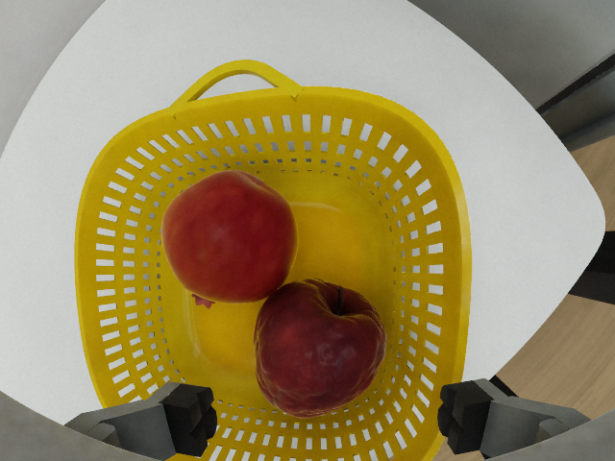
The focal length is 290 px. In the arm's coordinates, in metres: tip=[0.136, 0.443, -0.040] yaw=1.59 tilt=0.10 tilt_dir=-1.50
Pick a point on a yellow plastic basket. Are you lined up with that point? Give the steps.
Yellow plastic basket: at (356, 254)
Spot straight below the gripper: (334, 370)
Gap right in the picture ~ 0.010 m
Gap up in the picture ~ 0.047 m
Picture right, in the arm's axes = (cos(yaw), sin(yaw)) = (cos(1.59), sin(1.59)) = (-0.019, 1.000)
Picture up, in the arm's axes = (-sin(yaw), cos(yaw)) = (-1.000, -0.019)
Move = gap right * picture right + gap up * picture up = 0.010 * (-0.019, 1.000) + 0.047 * (-1.000, -0.019) = (-0.047, 0.009) m
Target = tip + move = (0.136, 0.443) + (-0.047, 0.009) = (0.089, 0.452) m
Distance to move = sqrt((-0.047)**2 + 0.009**2) = 0.048 m
Lined up (within 0.02 m)? 0.048 >= 0.02, so no
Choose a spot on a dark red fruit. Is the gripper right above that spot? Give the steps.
Dark red fruit: at (338, 350)
Spot straight below the gripper: (334, 370)
Gap right in the picture ~ 0.002 m
Gap up in the picture ~ 0.008 m
Picture right, in the arm's axes = (cos(yaw), sin(yaw)) = (cos(1.59), sin(1.59)) = (-0.019, 1.000)
Picture up, in the arm's axes = (-sin(yaw), cos(yaw)) = (-1.000, -0.019)
Move = gap right * picture right + gap up * picture up = 0.002 * (-0.019, 1.000) + 0.008 * (-1.000, -0.019) = (-0.008, 0.002) m
Target = tip + move = (0.136, 0.443) + (-0.008, 0.002) = (0.128, 0.445) m
Distance to move = sqrt((-0.008)**2 + 0.002**2) = 0.008 m
Lined up (within 0.02 m)? 0.008 < 0.02, so yes
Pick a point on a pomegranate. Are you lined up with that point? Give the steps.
Pomegranate: at (209, 234)
Spot straight below the gripper: (334, 370)
Gap right in the picture ~ -0.051 m
Gap up in the picture ~ 0.056 m
Picture right, in the arm's axes = (cos(yaw), sin(yaw)) = (cos(1.59), sin(1.59)) = (-0.019, 1.000)
Picture up, in the arm's axes = (-sin(yaw), cos(yaw)) = (-1.000, -0.019)
Move = gap right * picture right + gap up * picture up = -0.051 * (-0.019, 1.000) + 0.056 * (-1.000, -0.019) = (-0.055, -0.052) m
Target = tip + move = (0.136, 0.443) + (-0.055, -0.052) = (0.081, 0.391) m
Distance to move = sqrt((-0.055)**2 + (-0.052)**2) = 0.076 m
Lined up (within 0.02 m)? 0.076 >= 0.02, so no
